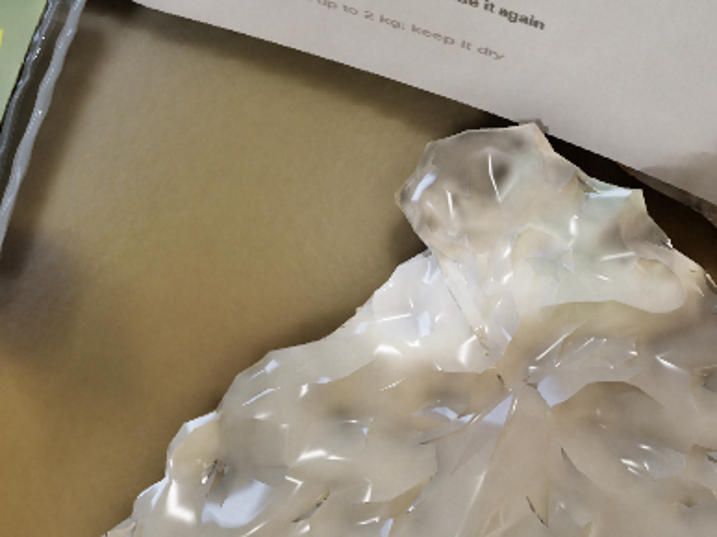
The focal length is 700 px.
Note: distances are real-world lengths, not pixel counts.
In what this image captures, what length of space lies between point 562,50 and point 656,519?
0.105m

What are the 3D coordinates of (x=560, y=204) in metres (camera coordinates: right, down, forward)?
(0.041, -0.013, 0.139)

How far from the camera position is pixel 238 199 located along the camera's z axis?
0.165m

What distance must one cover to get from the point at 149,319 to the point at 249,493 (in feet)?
0.159

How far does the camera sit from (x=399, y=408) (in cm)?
14.2

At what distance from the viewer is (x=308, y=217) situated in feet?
0.537

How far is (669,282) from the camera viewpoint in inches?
5.40

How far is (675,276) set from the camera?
13.6 cm

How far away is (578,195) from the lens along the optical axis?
0.462 ft

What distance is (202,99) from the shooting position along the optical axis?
17.2 cm

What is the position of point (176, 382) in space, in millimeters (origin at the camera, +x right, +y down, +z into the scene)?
(-43, 27, 159)

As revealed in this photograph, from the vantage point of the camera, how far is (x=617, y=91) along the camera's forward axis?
13.1cm

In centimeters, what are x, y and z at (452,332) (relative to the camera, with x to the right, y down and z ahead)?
(1.9, 1.3, 13.8)

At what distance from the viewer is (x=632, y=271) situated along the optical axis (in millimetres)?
136
